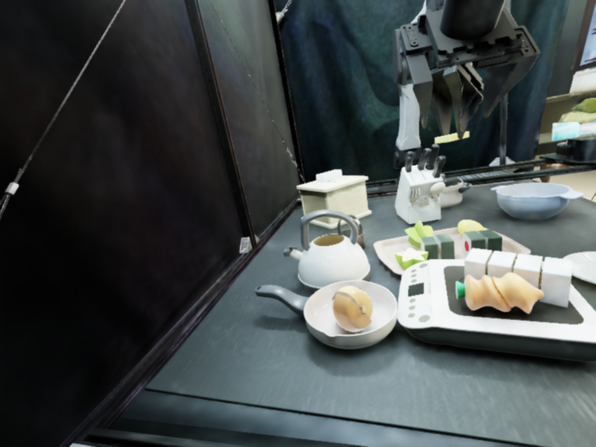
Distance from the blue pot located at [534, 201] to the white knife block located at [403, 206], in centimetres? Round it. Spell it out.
Twenty-four centimetres.

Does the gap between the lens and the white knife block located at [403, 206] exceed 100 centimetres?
No.

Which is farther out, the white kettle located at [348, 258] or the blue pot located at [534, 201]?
The blue pot.

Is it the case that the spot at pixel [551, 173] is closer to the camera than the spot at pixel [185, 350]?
No.

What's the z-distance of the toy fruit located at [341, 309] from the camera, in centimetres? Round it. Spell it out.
Thirty-three centimetres.

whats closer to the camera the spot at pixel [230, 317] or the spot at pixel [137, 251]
The spot at pixel [137, 251].

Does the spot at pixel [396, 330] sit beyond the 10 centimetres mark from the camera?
Yes.

